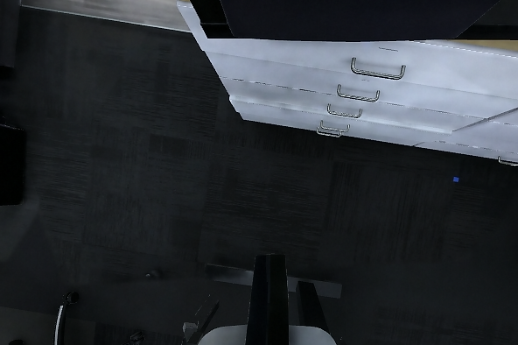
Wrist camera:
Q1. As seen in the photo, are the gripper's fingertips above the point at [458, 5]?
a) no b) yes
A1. a) no

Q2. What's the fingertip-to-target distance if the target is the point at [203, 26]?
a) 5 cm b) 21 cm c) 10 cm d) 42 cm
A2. d) 42 cm

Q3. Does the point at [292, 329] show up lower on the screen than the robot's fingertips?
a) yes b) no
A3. a) yes

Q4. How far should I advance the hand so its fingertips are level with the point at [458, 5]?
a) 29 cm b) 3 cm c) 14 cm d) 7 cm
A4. a) 29 cm

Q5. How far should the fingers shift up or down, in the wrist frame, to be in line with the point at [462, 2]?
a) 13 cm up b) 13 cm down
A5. a) 13 cm up

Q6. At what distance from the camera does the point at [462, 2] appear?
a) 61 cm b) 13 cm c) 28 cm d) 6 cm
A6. c) 28 cm

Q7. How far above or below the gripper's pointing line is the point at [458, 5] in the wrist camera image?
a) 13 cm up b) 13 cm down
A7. a) 13 cm up

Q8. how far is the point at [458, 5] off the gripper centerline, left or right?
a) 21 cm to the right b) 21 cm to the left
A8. a) 21 cm to the right

